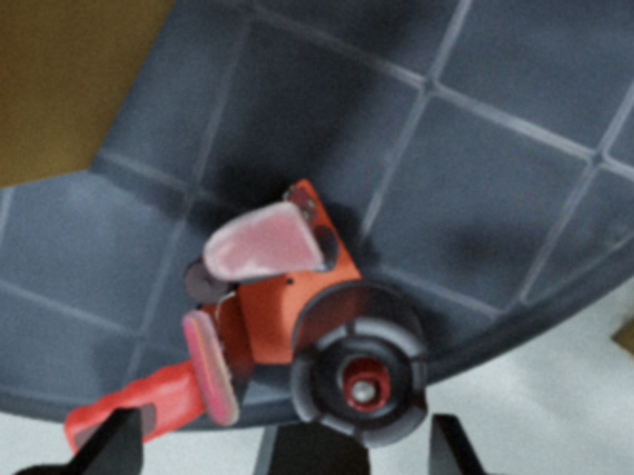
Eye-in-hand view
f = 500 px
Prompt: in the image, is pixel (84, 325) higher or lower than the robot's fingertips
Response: Higher.

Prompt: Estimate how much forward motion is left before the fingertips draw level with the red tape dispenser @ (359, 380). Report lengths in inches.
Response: Around 3.2 in.

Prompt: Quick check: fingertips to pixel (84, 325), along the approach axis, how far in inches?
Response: Around 5.9 in.

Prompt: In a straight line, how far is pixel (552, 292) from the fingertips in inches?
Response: Around 8.0 in.

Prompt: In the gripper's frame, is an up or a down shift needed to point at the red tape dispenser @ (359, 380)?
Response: Down.

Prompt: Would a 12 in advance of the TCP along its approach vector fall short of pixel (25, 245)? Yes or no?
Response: No.

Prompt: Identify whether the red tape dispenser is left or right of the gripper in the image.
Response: Right.

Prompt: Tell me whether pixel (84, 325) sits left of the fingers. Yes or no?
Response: Yes.

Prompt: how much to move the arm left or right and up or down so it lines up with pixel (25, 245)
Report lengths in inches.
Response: 6.7 in to the left, then 1.4 in up.

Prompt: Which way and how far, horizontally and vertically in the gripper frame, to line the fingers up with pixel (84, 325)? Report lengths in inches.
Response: 5.5 in to the left, then 0.6 in down.

